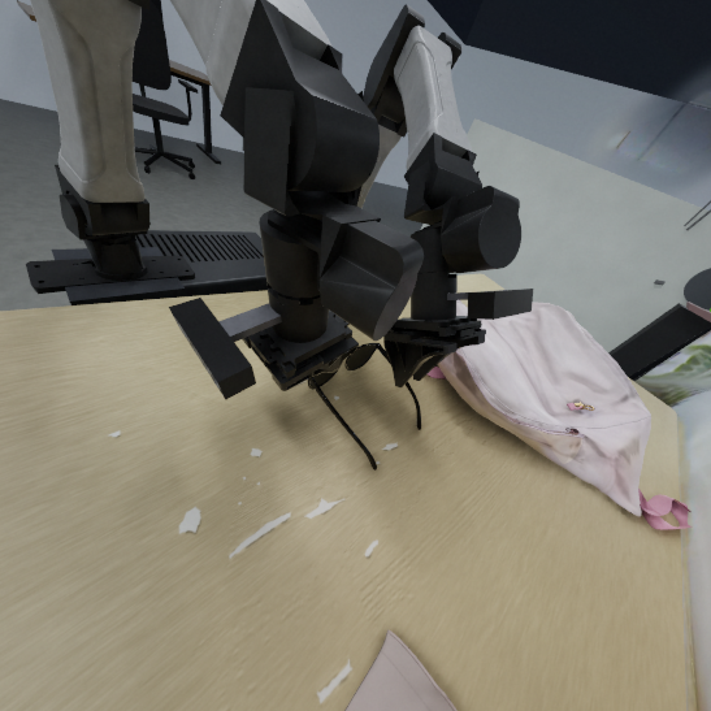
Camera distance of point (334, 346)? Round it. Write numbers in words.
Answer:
twenty-nine centimetres
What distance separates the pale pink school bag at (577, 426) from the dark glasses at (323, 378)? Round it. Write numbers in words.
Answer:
forty-six centimetres
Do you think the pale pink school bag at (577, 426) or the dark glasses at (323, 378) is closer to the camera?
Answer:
the dark glasses
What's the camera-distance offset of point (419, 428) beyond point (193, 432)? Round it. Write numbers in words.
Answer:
ten centimetres
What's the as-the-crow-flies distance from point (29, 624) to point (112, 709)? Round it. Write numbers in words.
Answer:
eight centimetres
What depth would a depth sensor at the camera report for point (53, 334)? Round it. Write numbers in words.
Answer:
thirty-two centimetres
